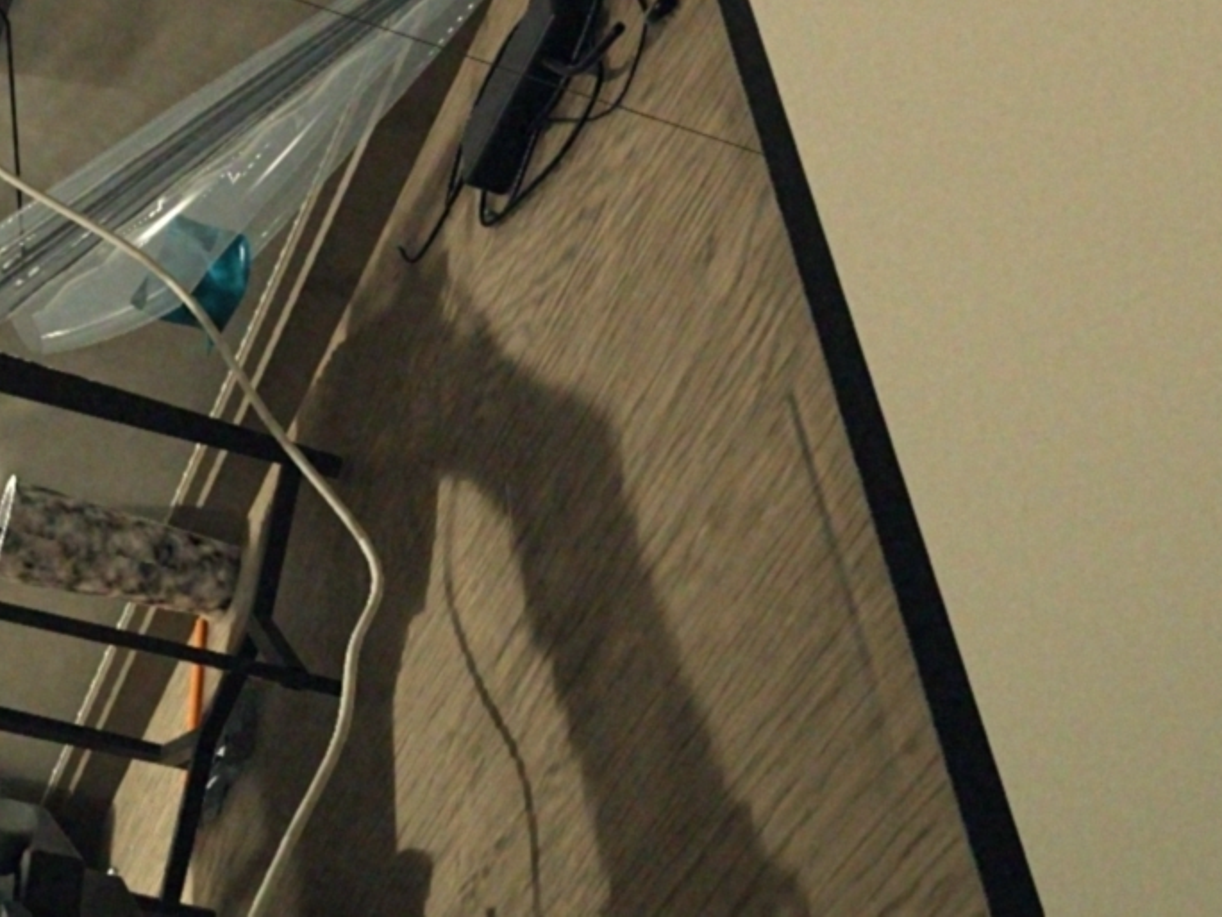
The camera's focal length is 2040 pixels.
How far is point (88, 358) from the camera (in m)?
1.63
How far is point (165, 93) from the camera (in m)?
1.47
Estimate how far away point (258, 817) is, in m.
1.44
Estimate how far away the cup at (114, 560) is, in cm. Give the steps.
Real span ~ 7.2 cm
Edge pixels: (105, 598), (126, 513)
Span in the image = sqrt((126 - 105)**2 + (598 - 513)**2) = 88 px
Distance = focal length * real span / span in the image = 2040 * 7.2 / 88 = 166.9 cm
